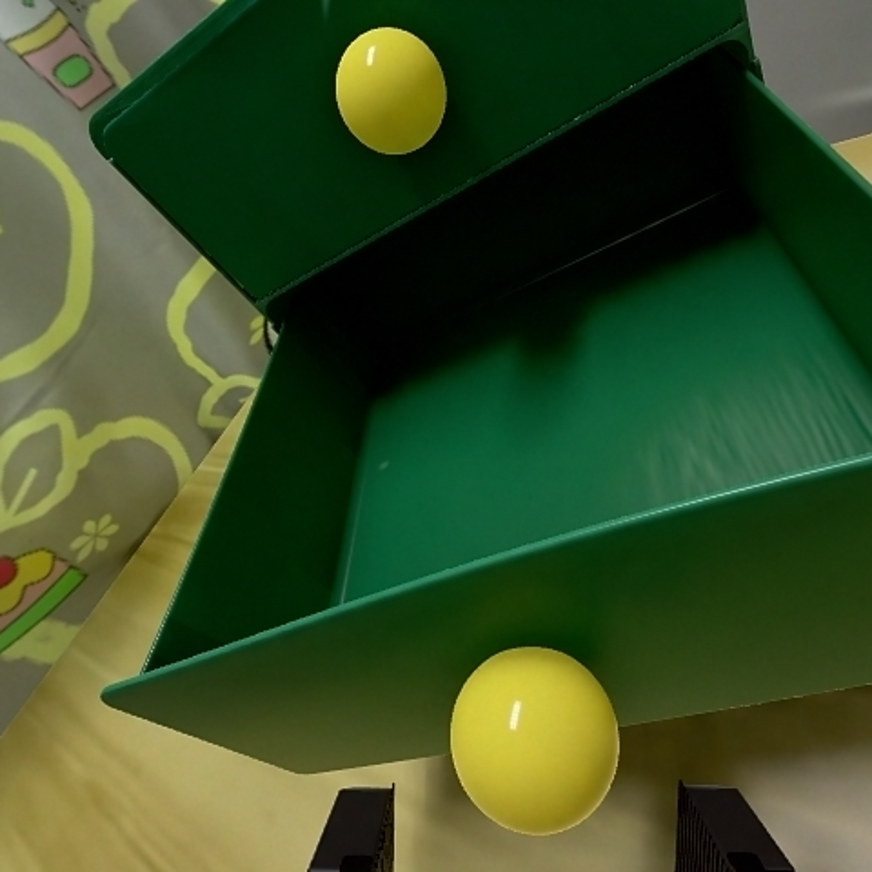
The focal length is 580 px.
Align with the surface at <600, 445>: left or right?
right
how far do the fingers have to go forward to get to the surface at <600, 445>
approximately 102 mm
